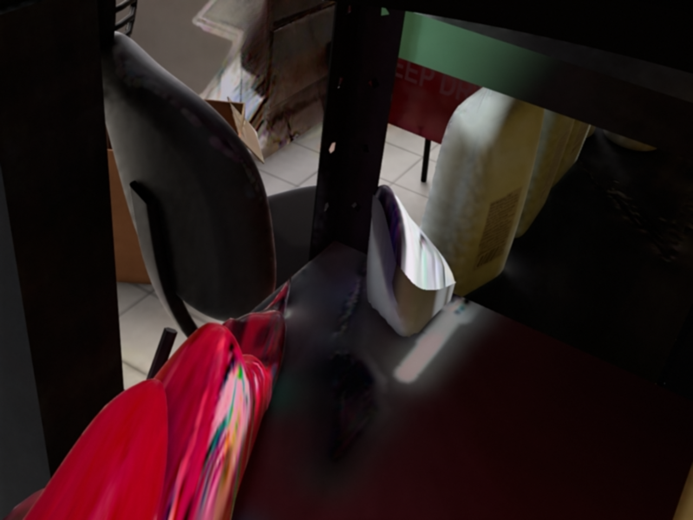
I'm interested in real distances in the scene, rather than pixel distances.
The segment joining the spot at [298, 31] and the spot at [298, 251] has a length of 122.7cm.
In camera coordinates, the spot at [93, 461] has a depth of 39.0cm.
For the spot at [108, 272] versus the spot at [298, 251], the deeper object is the spot at [298, 251].
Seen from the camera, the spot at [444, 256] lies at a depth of 75.1cm.
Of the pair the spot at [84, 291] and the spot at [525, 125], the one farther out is the spot at [84, 291].
